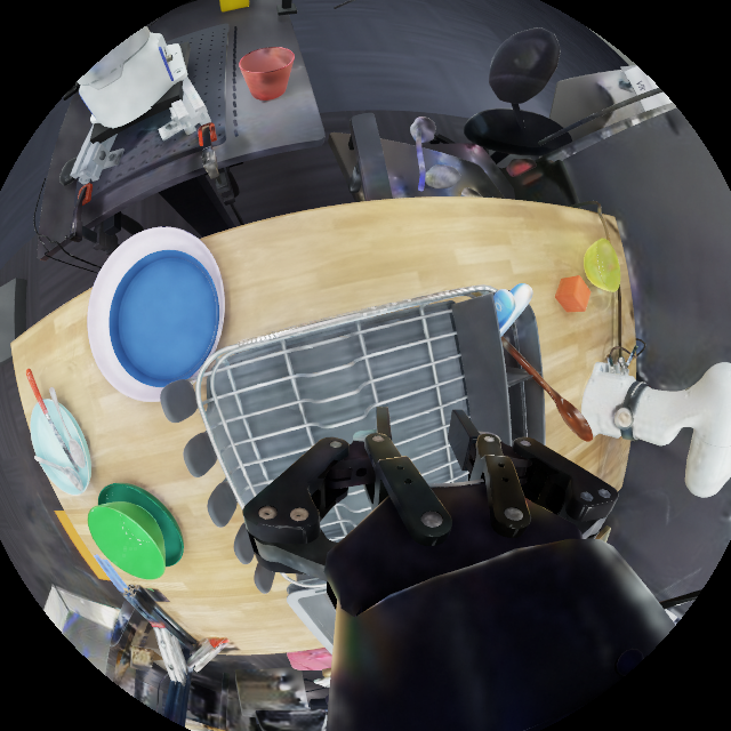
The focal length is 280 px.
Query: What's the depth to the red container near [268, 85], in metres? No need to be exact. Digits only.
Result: 0.25
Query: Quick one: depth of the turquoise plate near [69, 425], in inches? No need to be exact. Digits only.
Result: 11
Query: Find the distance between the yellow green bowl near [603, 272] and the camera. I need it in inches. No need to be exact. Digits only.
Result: 18
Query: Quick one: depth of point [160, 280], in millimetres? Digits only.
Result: 304
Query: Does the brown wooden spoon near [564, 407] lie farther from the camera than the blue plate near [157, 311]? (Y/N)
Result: N.
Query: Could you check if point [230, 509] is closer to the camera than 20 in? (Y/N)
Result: Y.
